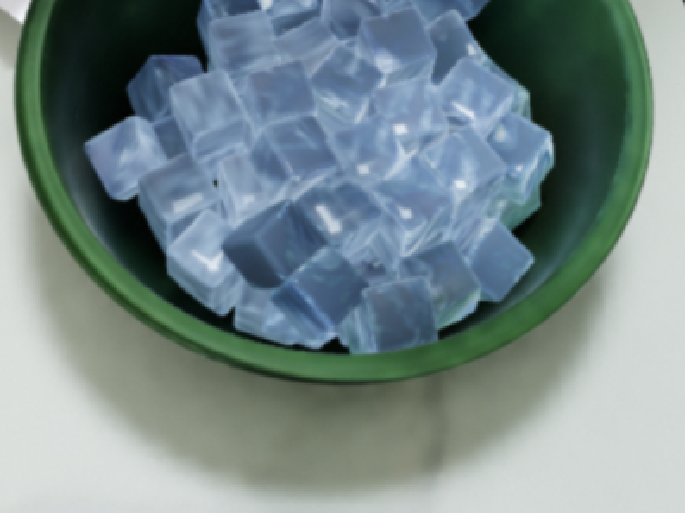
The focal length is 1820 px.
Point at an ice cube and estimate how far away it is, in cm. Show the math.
Location: (333, 209)
Edge pixels: (319, 182), (362, 246)
Apparent size = √((362 − 319)² + (246 − 182)²) = 77 px
True size ≈ 2.2 cm
Distance = focal length × true size ÷ apparent size = 1820 × 2.2 ÷ 77 = 52.0 cm
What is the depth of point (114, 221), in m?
0.536
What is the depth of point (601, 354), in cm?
53.5
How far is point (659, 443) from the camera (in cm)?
52.3
